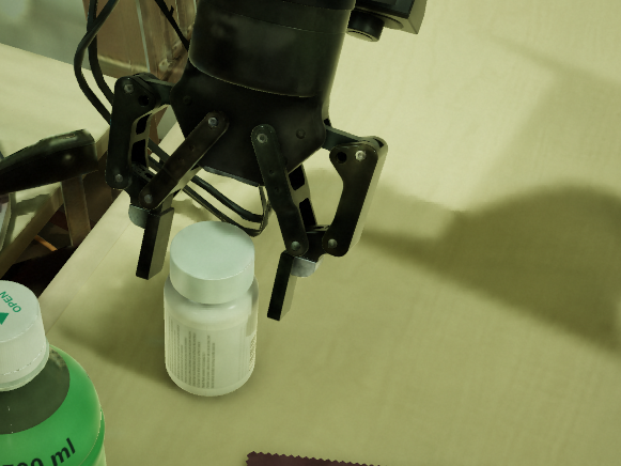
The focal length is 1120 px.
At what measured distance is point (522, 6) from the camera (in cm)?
95.2

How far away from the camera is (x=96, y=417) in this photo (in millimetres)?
419

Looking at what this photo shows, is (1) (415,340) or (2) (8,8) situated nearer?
(1) (415,340)

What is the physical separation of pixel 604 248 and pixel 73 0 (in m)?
1.34

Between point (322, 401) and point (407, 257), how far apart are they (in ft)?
0.43

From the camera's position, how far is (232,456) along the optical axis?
1.951ft

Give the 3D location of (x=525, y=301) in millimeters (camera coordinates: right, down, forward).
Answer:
(133, 43, 695)

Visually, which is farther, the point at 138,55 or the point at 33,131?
the point at 138,55

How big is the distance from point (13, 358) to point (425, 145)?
0.47 m

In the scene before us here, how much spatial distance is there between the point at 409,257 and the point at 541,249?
88mm

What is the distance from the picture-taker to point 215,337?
1.924ft

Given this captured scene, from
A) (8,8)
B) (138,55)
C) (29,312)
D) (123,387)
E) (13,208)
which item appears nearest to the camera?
(29,312)

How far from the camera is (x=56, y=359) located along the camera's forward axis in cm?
41.3

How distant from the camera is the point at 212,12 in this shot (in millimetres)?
528

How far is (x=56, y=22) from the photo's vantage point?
192.0cm

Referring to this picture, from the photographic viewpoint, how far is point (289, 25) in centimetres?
51.8

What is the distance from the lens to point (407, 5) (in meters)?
0.59

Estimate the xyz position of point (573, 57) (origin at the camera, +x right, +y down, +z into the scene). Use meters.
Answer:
(0.212, -0.142, 0.901)

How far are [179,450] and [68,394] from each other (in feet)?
0.65

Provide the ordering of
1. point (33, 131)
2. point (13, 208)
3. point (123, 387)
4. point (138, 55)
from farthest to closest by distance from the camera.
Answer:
point (138, 55) > point (33, 131) > point (13, 208) > point (123, 387)

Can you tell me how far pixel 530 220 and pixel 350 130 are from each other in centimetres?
14.8

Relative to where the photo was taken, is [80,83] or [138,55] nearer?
[80,83]

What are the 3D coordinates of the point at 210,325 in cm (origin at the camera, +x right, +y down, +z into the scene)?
(-5.2, 4.8, 58.0)
